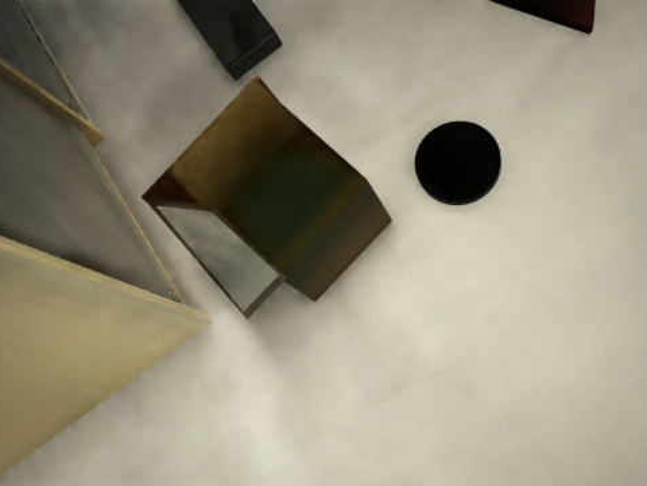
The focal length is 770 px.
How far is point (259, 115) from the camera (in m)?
0.71
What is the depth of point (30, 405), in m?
0.73
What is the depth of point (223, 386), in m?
0.81
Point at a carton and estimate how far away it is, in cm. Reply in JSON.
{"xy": [287, 215], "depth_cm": 67.6}
